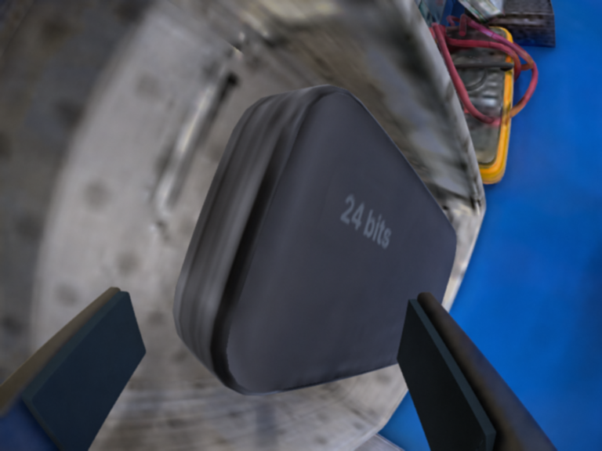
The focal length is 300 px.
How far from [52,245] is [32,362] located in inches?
2.88

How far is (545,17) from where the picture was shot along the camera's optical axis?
17.8 centimetres

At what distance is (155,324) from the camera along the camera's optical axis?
5.32 inches

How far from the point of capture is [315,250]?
0.298ft

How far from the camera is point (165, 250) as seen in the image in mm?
128

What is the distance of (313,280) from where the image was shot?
0.093 meters

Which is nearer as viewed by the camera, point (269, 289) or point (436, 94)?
point (269, 289)

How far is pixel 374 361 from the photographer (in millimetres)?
142

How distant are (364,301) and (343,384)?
182mm

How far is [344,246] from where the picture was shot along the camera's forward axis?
4.01 inches

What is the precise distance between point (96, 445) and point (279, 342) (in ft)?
0.382

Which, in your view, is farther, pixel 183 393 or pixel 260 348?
pixel 183 393

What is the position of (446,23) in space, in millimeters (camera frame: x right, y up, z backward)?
(184, 257, -292)

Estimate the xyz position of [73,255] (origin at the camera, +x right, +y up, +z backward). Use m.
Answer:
(-0.093, -0.012, -0.099)

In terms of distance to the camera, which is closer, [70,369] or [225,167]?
[70,369]

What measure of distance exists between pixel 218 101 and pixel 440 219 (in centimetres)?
14.5

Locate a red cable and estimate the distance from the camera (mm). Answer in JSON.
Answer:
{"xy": [488, 31], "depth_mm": 202}

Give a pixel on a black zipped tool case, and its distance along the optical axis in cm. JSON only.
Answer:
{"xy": [262, 285], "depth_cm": 7.7}

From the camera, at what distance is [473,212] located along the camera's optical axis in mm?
234
